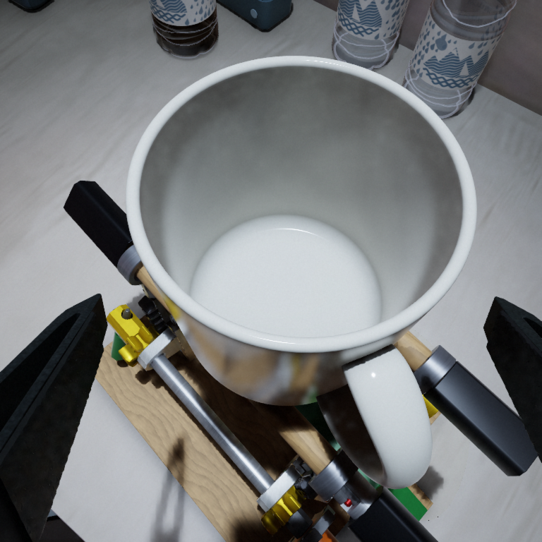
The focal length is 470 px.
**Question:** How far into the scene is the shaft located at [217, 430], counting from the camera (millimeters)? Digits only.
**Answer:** 266

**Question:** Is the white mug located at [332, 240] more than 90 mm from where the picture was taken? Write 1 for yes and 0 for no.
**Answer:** 1

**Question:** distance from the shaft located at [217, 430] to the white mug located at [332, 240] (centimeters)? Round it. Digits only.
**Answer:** 13

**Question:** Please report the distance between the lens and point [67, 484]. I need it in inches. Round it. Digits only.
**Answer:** 12

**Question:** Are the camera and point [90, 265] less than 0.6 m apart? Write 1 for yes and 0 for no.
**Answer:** 1

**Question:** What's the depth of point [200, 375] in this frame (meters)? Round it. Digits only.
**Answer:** 0.34

